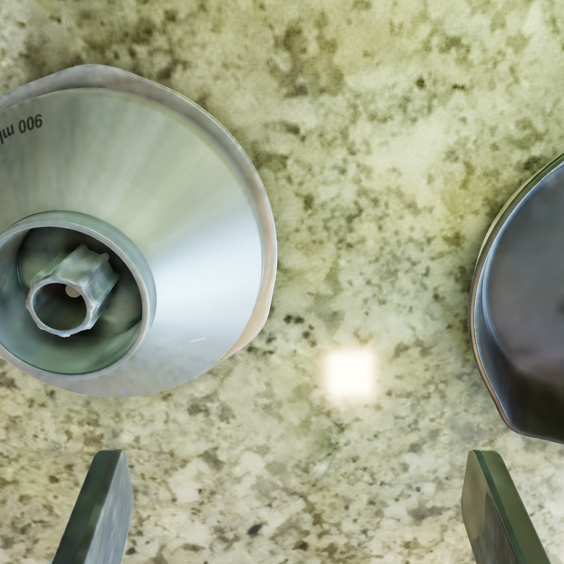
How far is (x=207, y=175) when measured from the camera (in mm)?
197

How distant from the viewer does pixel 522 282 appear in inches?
10.27

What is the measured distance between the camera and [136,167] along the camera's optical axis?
7.31 inches

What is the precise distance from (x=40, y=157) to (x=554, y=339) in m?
0.244

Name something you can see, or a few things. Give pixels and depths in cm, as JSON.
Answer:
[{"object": "grey cone", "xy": [143, 295], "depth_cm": 17.3}]

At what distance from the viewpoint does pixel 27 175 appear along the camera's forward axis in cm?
18.1

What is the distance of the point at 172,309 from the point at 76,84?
0.300 feet

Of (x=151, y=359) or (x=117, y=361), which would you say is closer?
(x=117, y=361)

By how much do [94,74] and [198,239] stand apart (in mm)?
74

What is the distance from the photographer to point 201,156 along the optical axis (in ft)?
0.647

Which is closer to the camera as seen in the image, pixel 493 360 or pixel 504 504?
pixel 504 504

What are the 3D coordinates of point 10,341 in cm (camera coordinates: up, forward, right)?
(-2.0, 18.3, -9.0)

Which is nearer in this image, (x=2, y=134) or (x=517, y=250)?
(x=2, y=134)

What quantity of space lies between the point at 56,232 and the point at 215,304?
62mm

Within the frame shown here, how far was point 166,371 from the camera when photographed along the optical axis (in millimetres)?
219

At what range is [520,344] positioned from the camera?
0.895ft

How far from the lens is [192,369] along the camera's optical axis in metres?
0.227

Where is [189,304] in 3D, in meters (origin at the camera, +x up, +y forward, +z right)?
(-0.008, 0.197, -0.033)
